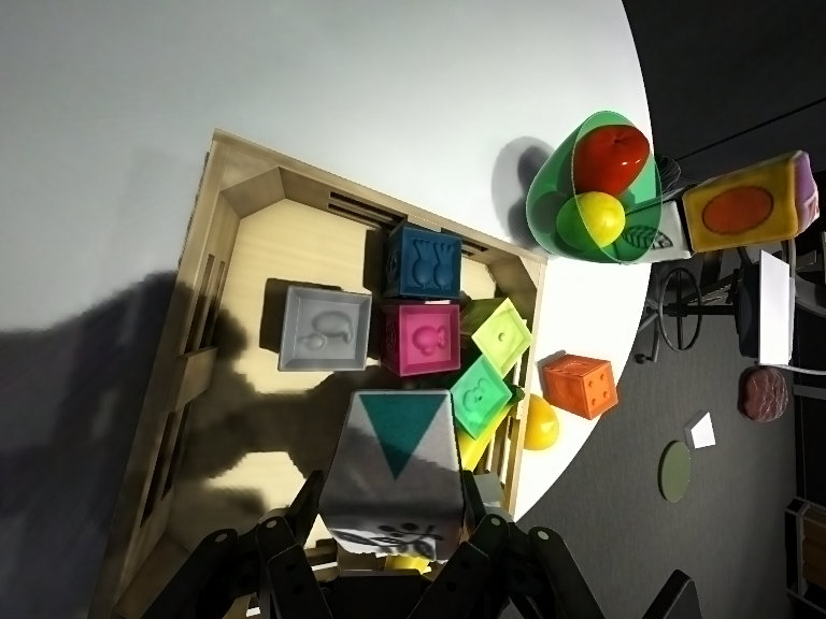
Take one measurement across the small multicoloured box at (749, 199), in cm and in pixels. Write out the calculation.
Physical size ≈ 8.5 cm
Opposite edges: (741, 168), (761, 243)
Apparent size = √((761 - 741)² + (243 - 168)²) = 78 px
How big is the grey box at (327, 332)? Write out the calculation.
Physical size ≈ 5.4 cm
Opposite edges: (282, 327), (368, 337)
Apparent size = √((368 - 282)² + (337 - 327)²) = 87 px
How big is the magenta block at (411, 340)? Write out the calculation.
Physical size ≈ 7.3 cm
Opposite edges: (380, 340), (460, 340)
Apparent size = 460 - 380 = 80 px
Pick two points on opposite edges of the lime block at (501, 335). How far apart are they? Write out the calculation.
Physical size ≈ 7.3 cm
Opposite edges: (465, 307), (523, 353)
Apparent size = √((523 - 465)² + (353 - 307)²) = 74 px
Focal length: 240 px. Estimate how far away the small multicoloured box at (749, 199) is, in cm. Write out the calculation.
Distance = focal length · physical size / apparent size = 240 · 8.5 / 78 = 26.2 cm
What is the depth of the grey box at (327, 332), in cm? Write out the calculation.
Distance = focal length · physical size / apparent size = 240 · 5.4 / 87 = 14.9 cm
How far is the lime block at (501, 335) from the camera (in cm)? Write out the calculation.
Distance = focal length · physical size / apparent size = 240 · 7.3 / 74 = 23.7 cm
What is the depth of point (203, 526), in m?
0.176
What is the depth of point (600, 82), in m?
0.373
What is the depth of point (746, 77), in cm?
98.9
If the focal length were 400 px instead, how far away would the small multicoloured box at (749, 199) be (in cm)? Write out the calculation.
Distance = focal length · physical size / apparent size = 400 · 8.5 / 78 = 43.6 cm
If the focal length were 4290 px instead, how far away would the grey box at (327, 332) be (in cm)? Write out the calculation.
Distance = focal length · physical size / apparent size = 4290 · 5.4 / 87 = 266.3 cm
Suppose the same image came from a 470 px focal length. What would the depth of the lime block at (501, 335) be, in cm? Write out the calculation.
Distance = focal length · physical size / apparent size = 470 · 7.3 / 74 = 46.4 cm
